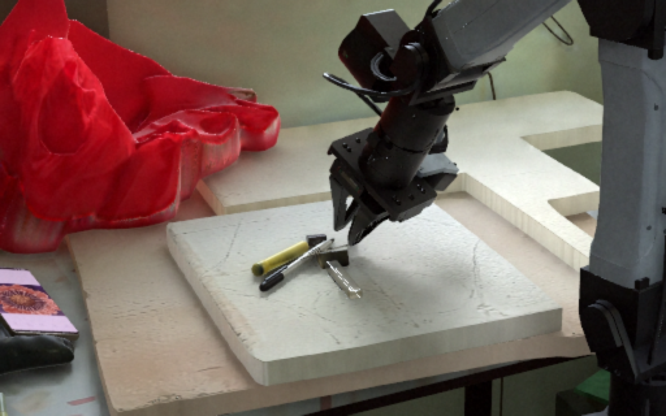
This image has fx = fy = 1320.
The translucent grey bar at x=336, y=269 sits 1.30 metres from the camera.
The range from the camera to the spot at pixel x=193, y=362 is 1.20 metres.
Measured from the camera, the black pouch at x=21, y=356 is 1.22 metres away.
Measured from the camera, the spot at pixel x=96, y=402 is 1.18 metres away.
